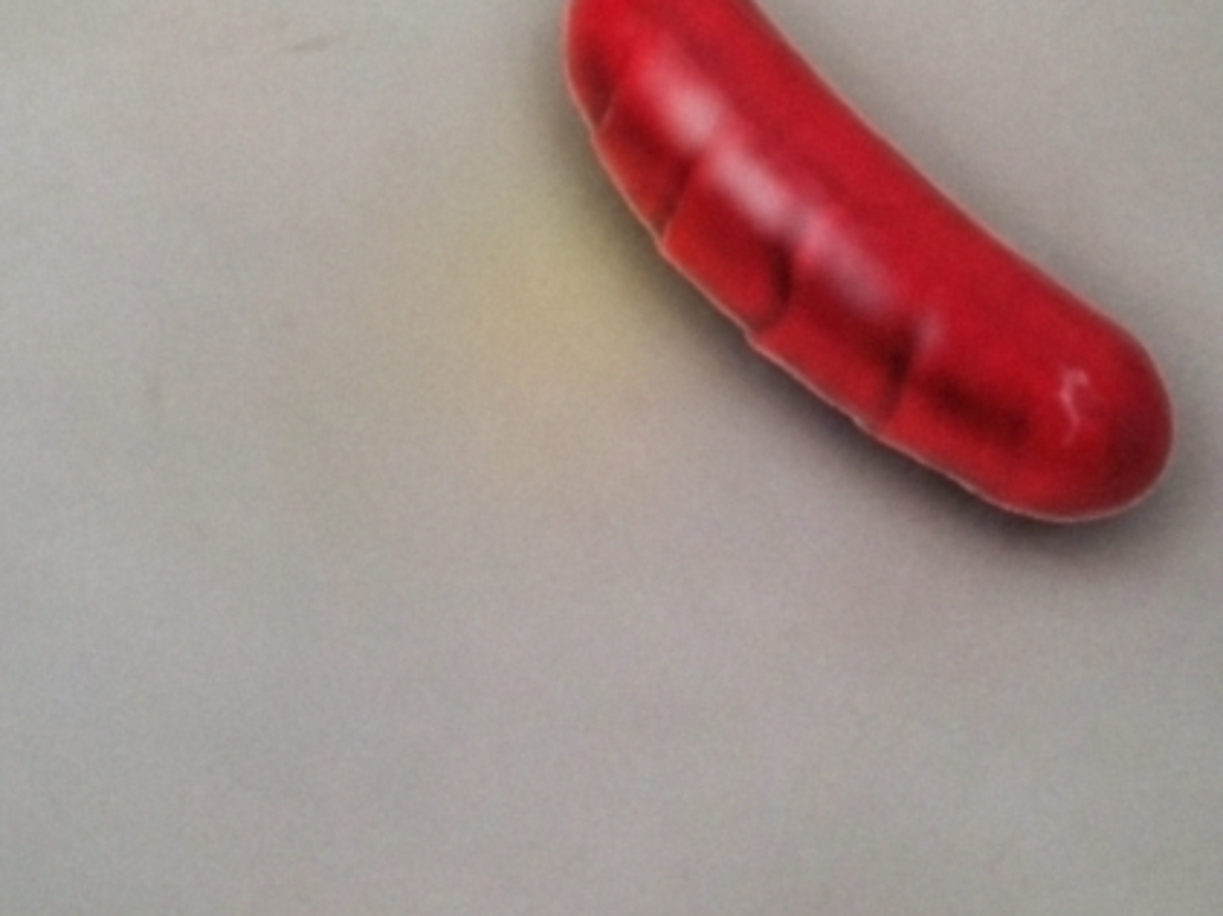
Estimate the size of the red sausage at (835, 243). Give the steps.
Actual span ≈ 9.2 cm
Opposite edges: (568, 3), (1129, 507)
Span in pixels = √((1129 - 568)² + (507 - 3)²) = 754 px
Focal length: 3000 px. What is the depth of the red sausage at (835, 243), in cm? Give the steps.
Depth = focal length × actual span / span in pixels = 3000 × 9.2 / 754 = 36.6 cm
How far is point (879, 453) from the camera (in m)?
0.364
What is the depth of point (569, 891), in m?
0.341
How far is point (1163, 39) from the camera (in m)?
0.390
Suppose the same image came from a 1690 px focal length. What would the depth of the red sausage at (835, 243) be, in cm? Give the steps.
Depth = focal length × actual span / span in pixels = 1690 × 9.2 / 754 = 20.6 cm
